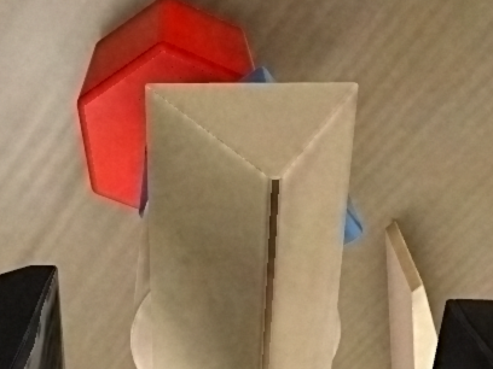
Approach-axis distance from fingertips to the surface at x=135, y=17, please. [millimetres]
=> The approach depth from the fingertips to the surface at x=135, y=17 is about 95 millimetres.
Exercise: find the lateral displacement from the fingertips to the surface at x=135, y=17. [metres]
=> I need to move sideways to line up with the surface at x=135, y=17, and the move is 0.022 metres left.
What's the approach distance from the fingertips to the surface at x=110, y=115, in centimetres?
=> Measured along the approach axis, the fingertips are short of the surface at x=110, y=115 by 5.9 centimetres.
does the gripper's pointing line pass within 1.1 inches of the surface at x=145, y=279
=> yes
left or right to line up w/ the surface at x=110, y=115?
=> Relative to the gripper, the surface at x=110, y=115 is on the left.
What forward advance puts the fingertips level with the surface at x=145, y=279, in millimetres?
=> The along-axis distance from the fingertips to the surface at x=145, y=279 works out to 6 millimetres.
